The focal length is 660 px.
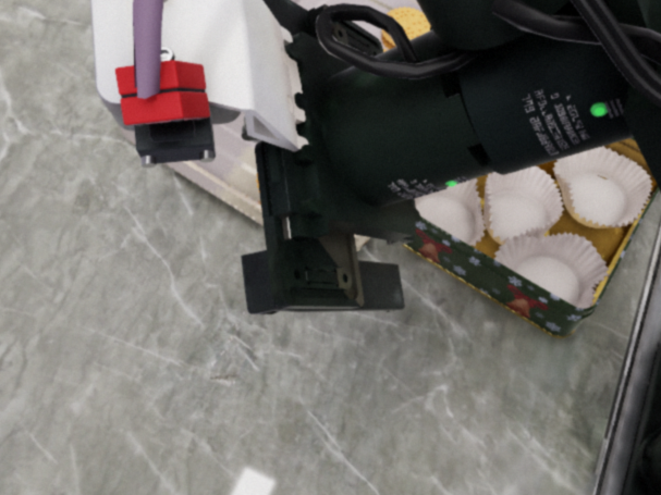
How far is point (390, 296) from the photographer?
0.984ft

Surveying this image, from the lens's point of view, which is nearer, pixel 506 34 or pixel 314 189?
pixel 506 34

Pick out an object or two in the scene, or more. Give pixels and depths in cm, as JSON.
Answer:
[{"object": "white paper cup", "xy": [620, 196], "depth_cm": 57.8}]

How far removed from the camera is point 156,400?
1.607 ft

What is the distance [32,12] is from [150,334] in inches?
14.90

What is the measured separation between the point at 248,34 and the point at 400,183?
3.14 inches

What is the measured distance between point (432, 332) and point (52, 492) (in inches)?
11.68

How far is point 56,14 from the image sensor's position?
0.668m

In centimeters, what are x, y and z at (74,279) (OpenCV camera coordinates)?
(-20.6, 2.5, 53.4)

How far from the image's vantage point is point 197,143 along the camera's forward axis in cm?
19.1

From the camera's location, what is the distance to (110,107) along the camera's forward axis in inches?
7.71

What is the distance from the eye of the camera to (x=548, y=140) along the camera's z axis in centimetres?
21.4

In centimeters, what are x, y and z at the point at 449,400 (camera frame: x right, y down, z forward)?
(8.9, 11.5, 49.4)

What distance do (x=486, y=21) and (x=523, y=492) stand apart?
0.376 m

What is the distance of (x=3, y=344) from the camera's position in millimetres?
508

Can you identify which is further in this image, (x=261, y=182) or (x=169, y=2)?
(x=261, y=182)

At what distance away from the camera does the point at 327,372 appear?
0.502 metres

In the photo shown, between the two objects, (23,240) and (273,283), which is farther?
(23,240)
